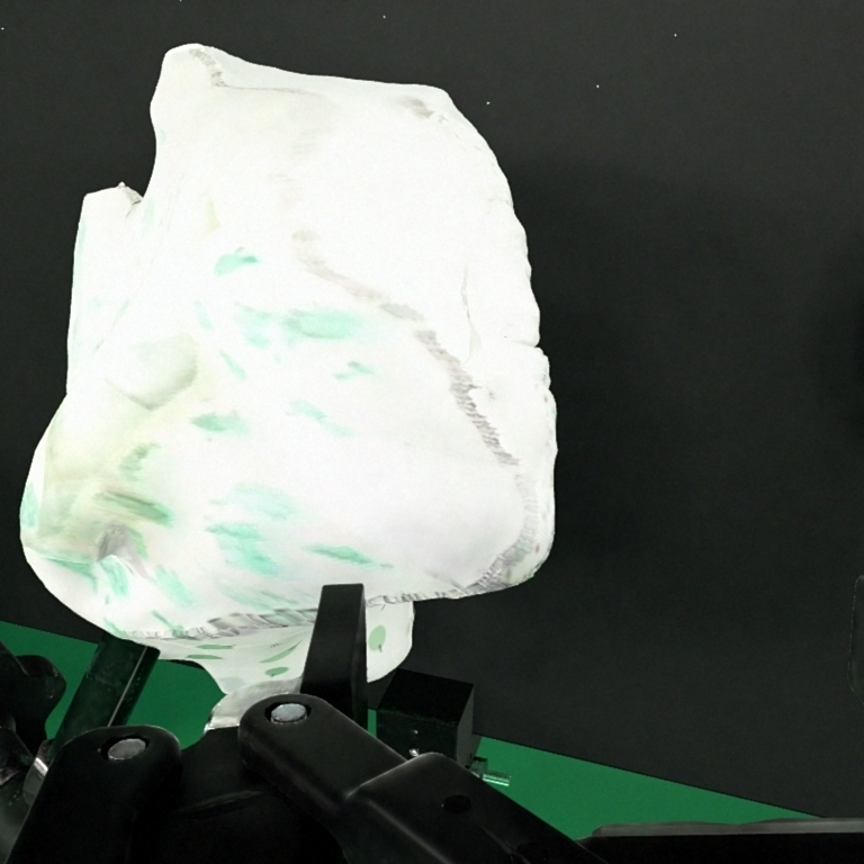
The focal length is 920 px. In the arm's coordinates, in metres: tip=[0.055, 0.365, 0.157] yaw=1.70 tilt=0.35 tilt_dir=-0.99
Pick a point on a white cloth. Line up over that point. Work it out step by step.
White cloth: at (281, 348)
Where the gripper would land: (672, 276)
Gap right in the image ≈ -0.083 m
Gap up in the image ≈ 0.027 m, ignoring height (the point only appears below the landing spot because of the viewpoint)
Image right, in the arm's axes = (cos(yaw), sin(yaw)) = (cos(1.70), sin(1.70)) = (-0.129, 0.992)
Image up, in the arm's axes = (-sin(yaw), cos(yaw)) = (-0.992, -0.129)
Move = gap right * image right + gap up * image up = -0.083 * (-0.129, 0.992) + 0.027 * (-0.992, -0.129) = (-0.016, -0.086) m
New position = tip + move = (0.055, 0.365) + (-0.016, -0.086) = (0.039, 0.279) m
Length of the move = sqrt((-0.016)^2 + (-0.086)^2) = 0.087 m
Already lined up (within 0.02 m)? 0.087 >= 0.02, so no
